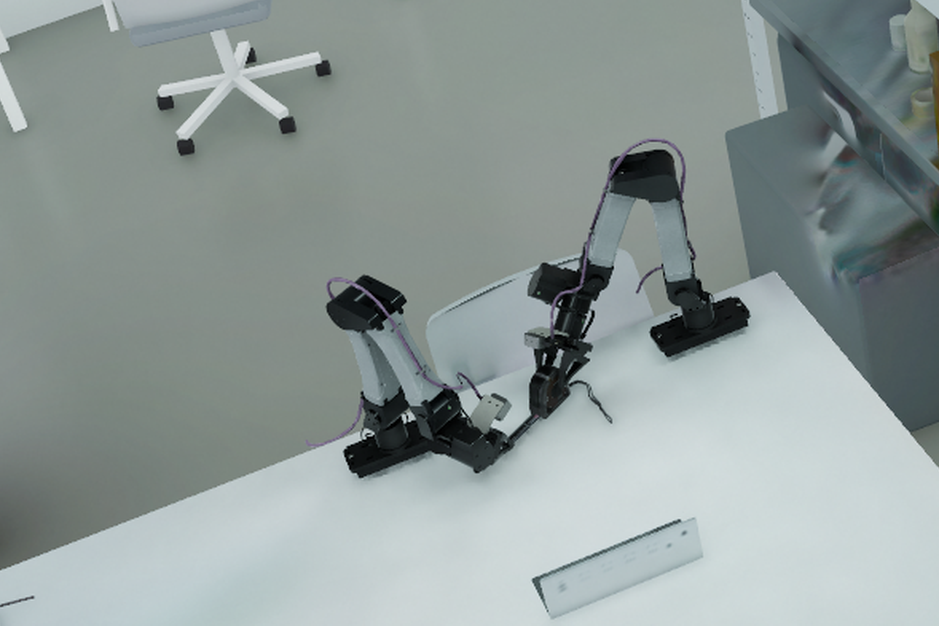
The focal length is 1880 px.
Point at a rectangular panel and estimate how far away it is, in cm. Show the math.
Location: (641, 566)
Edges: (545, 600), (699, 536)
Apparent span = sqrt((699 - 545)**2 + (600 - 536)**2) = 167 px
Physical span ~ 29.4 cm
Depth = focal length * physical span / apparent span = 1880 * 29.4 / 167 = 331.0 cm
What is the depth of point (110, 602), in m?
3.565
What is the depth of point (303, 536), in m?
3.600
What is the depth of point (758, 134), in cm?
474.0
